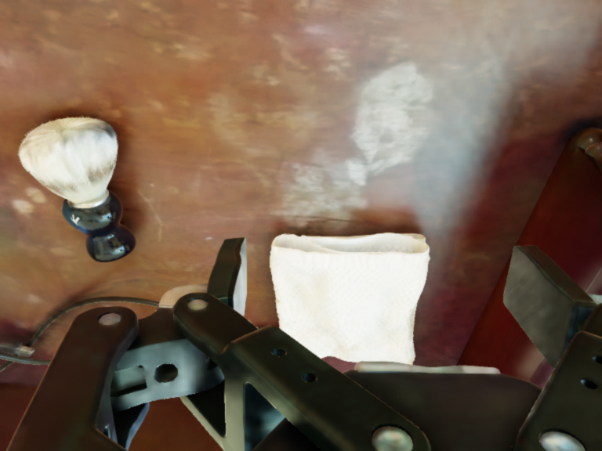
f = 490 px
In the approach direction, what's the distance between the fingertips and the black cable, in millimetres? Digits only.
219
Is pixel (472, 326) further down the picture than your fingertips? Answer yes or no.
yes
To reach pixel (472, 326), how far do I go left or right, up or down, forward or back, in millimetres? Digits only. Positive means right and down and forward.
133, 183, 219
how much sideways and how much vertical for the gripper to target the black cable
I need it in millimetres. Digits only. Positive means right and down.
-281, 208
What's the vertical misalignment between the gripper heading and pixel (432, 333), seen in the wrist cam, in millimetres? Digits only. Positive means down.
194
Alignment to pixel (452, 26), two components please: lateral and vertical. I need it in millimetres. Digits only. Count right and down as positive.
67, -72
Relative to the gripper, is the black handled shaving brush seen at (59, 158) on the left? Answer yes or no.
yes
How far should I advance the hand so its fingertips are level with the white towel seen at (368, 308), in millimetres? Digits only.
172
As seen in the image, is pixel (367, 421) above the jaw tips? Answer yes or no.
no
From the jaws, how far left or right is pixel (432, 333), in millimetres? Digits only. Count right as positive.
99
